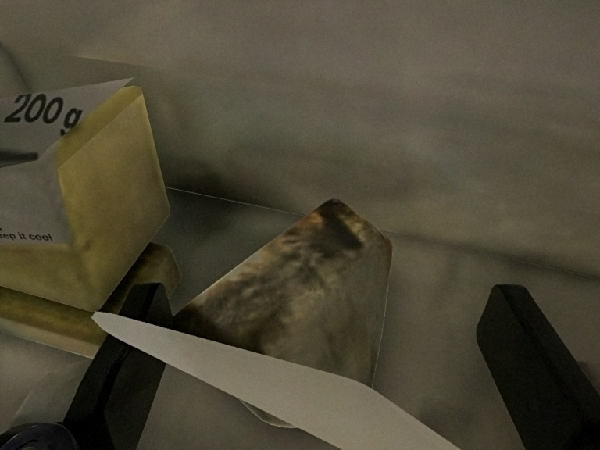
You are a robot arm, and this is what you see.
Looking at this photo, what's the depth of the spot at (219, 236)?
In camera coordinates, the spot at (219, 236) has a depth of 163 millimeters.
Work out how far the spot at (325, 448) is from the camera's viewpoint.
Seen from the camera, the spot at (325, 448) lies at a depth of 109 millimeters.
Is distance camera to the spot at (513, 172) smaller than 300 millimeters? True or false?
true
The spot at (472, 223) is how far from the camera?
The camera depth at the spot at (472, 223) is 146 millimeters.
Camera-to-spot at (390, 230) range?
The spot at (390, 230) sits 163 millimeters from the camera.
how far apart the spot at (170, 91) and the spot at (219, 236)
From the spot at (170, 91) to the spot at (219, 236) it is 61 millimeters.
